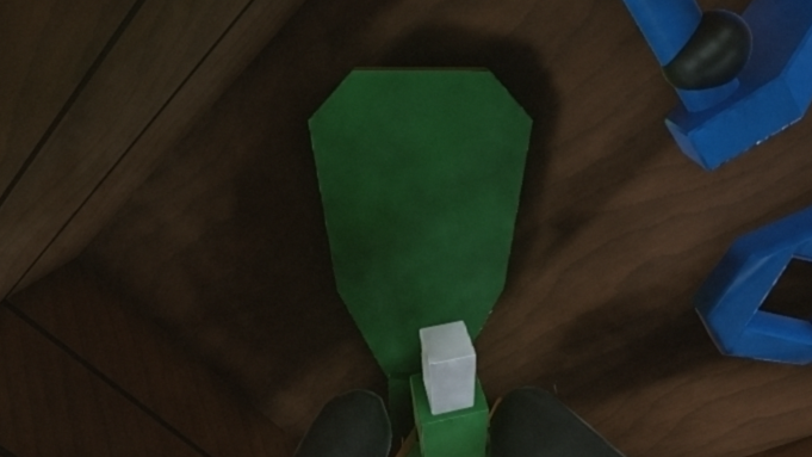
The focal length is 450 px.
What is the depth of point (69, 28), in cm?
3.7
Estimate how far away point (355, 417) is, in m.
0.088
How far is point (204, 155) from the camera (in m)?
0.092
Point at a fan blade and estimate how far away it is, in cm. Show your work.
Position in the image: (419, 224)
Endpoints: (332, 264), (512, 233)
Size in the image = sqrt((512 - 332)^2 + (264 - 233)^2) = 183 px
True size: about 3.5 cm
Depth = focal length * true size / size in the image = 450 * 3.5 / 183 = 8.6 cm
